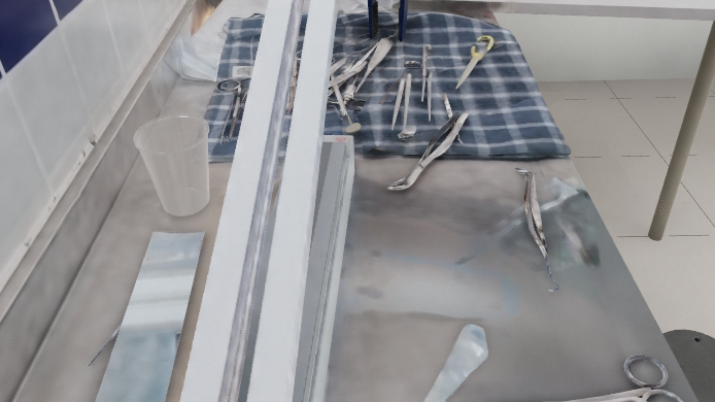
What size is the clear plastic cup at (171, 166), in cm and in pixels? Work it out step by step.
Actual size ≈ 9.9 cm
Opposite edges: (171, 114), (171, 214)
Size in the image = 214 - 114 = 100 px
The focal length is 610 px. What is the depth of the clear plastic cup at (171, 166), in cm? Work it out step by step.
Distance from the camera = focal length * actual size / size in the image = 610 * 9.9 / 100 = 60.4 cm
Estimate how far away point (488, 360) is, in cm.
45.8
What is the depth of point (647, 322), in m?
0.481
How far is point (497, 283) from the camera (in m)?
0.523
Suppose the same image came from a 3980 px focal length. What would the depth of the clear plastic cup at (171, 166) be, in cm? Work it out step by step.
Distance from the camera = focal length * actual size / size in the image = 3980 * 9.9 / 100 = 394.0 cm
